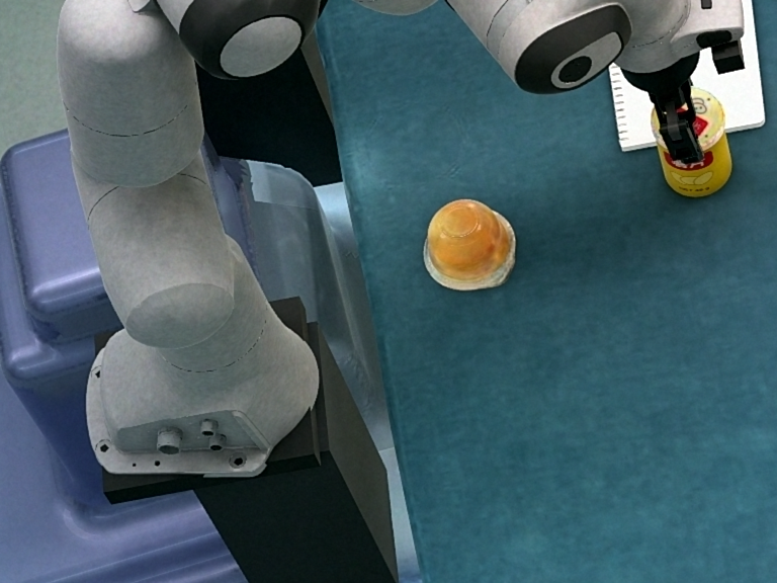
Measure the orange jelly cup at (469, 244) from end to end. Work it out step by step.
Real size ~ 8.7 cm
Edges: (469, 199), (469, 290)
Apparent size = 290 - 199 = 91 px
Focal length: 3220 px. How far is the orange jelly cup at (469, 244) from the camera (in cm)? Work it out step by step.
Depth = focal length * real size / apparent size = 3220 * 8.7 / 91 = 307.8 cm
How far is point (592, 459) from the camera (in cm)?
296.8
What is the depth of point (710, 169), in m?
3.047
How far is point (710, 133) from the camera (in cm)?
300.8
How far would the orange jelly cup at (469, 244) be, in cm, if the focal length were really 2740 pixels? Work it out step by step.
Depth = focal length * real size / apparent size = 2740 * 8.7 / 91 = 262.0 cm
